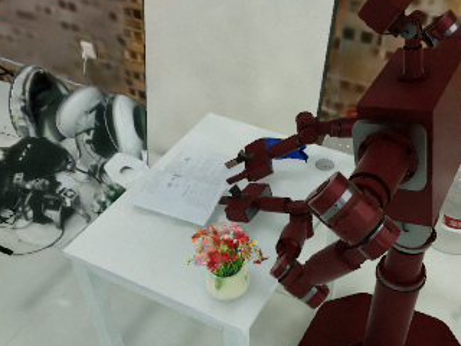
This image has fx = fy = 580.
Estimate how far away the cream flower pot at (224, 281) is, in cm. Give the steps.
True span ≈ 19.4 cm
Opposite edges: (205, 227), (247, 286)
Span in the image = √((247 − 205)² + (286 − 227)²) = 72 px
Distance from the camera = focal length × true span ÷ span in the image = 580 × 19.4 ÷ 72 = 156.3 cm
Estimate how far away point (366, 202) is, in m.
1.062
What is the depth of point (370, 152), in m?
1.176
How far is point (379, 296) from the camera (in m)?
1.720
